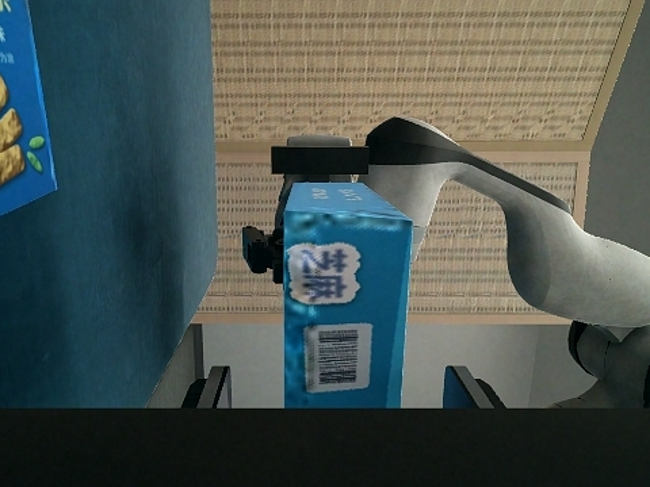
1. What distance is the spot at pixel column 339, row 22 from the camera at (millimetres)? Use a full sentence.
The spot at pixel column 339, row 22 is at a depth of 1179 millimetres.
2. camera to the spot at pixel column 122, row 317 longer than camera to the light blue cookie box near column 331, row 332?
yes
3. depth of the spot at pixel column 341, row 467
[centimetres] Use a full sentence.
Measured from the camera, the spot at pixel column 341, row 467 is 3.5 centimetres away.
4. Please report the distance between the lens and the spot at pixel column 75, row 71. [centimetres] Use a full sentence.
From the lens, the spot at pixel column 75, row 71 is about 34.3 centimetres away.
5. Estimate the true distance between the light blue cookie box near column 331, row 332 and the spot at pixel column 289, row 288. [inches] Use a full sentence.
The distance separating the light blue cookie box near column 331, row 332 and the spot at pixel column 289, row 288 is roughly 1.0 inches.
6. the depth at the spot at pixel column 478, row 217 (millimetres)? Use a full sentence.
The spot at pixel column 478, row 217 sits 1402 millimetres from the camera.
